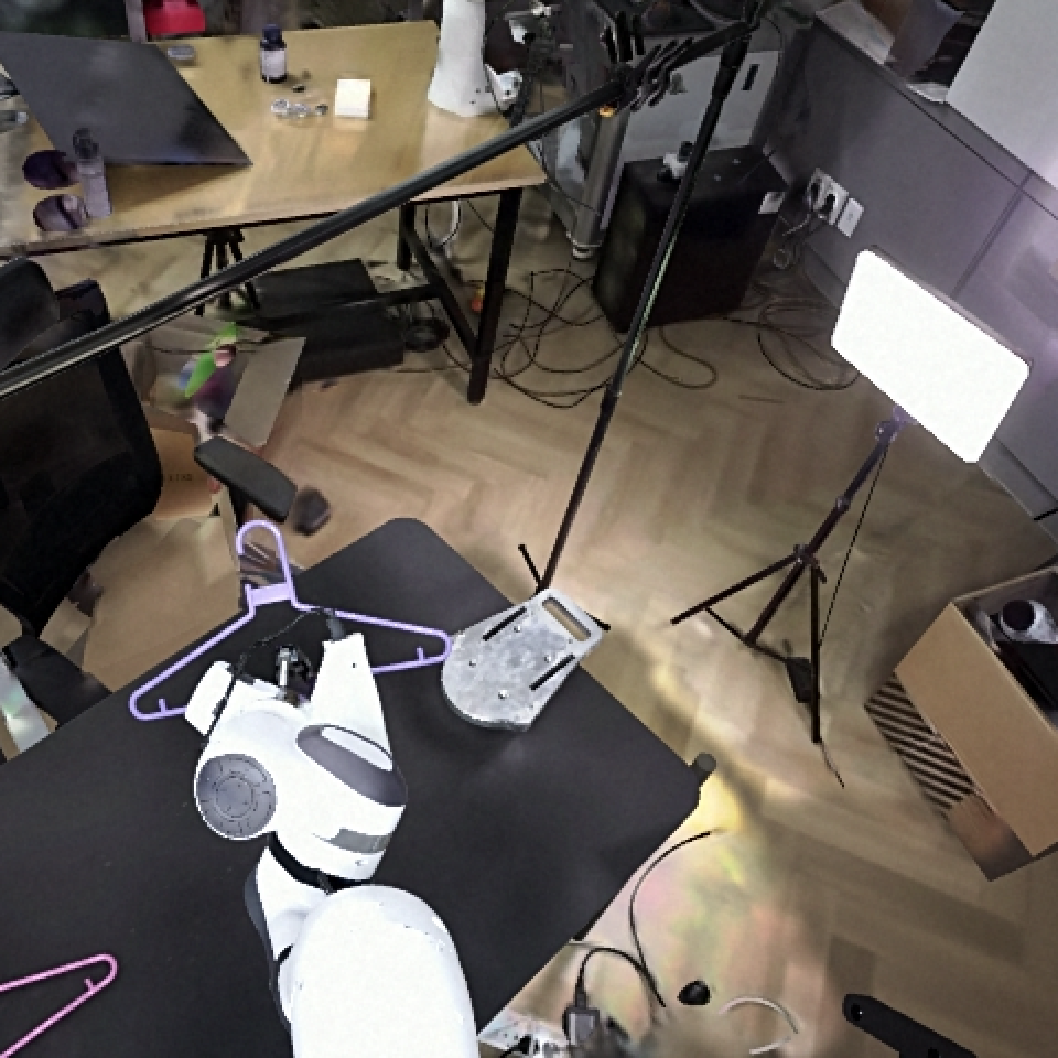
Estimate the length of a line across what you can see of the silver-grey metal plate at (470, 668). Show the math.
Real span ≈ 17.0 cm
Opposite edges: (475, 624), (556, 691)
Span in the image = √((556 - 475)² + (691 - 624)²) = 105 px
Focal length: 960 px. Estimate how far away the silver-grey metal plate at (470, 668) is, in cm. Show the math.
Depth = focal length × real span / span in the image = 960 × 17.0 / 105 = 155.4 cm
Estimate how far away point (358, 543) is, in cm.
168.0
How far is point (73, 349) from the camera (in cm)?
84.5
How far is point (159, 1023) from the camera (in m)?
1.20
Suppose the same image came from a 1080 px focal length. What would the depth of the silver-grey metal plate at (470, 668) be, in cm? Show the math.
Depth = focal length × real span / span in the image = 1080 × 17.0 / 105 = 174.9 cm
